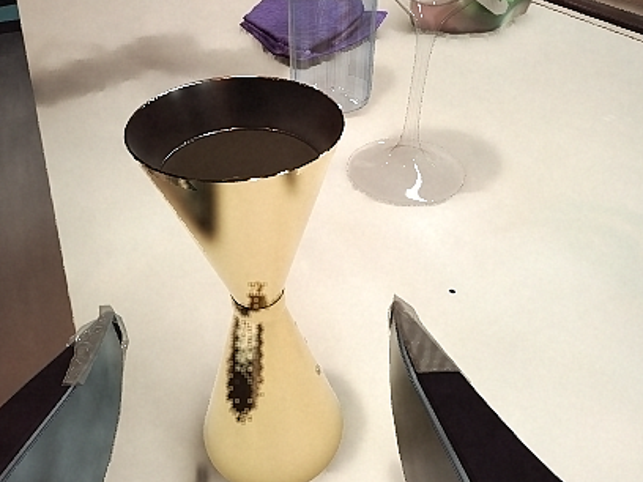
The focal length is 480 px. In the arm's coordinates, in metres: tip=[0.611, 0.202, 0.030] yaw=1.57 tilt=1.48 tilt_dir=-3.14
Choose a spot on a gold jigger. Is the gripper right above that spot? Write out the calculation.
Gold jigger: at (246, 169)
Spot straight below the gripper: (269, 452)
Gap right in the image ~ 0.000 m
Gap up in the image ~ 0.022 m
Image right, in the arm's axes = (cos(yaw), sin(yaw)) = (cos(1.57), sin(1.57)) = (0.001, 1.000)
Image up, in the arm's axes = (-sin(yaw), cos(yaw)) = (-1.000, 0.001)
Move = gap right * image right + gap up * image up = 0.000 * (0.001, 1.000) + 0.022 * (-1.000, 0.001) = (-0.022, 0.000) m
Target = tip + move = (0.611, 0.202) + (-0.022, 0.000) = (0.589, 0.202) m
Distance to move = sqrt((-0.022)**2 + 0.000**2) = 0.022 m
Lined up (within 0.02 m)? 0.022 >= 0.02, so no
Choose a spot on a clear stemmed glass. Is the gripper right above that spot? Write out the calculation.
Clear stemmed glass: at (424, 177)
Spot straight below the gripper: (269, 452)
Gap right in the image ~ 0.087 m
Gap up in the image ~ 0.171 m
Image right, in the arm's axes = (cos(yaw), sin(yaw)) = (cos(1.57), sin(1.57)) = (0.001, 1.000)
Image up, in the arm's axes = (-sin(yaw), cos(yaw)) = (-1.000, 0.001)
Move = gap right * image right + gap up * image up = 0.087 * (0.001, 1.000) + 0.171 * (-1.000, 0.001) = (-0.171, 0.087) m
Target = tip + move = (0.611, 0.202) + (-0.171, 0.087) = (0.440, 0.289) m
Distance to move = sqrt((-0.171)**2 + 0.087**2) = 0.192 m
Lined up (within 0.02 m)? 0.192 >= 0.02, so no
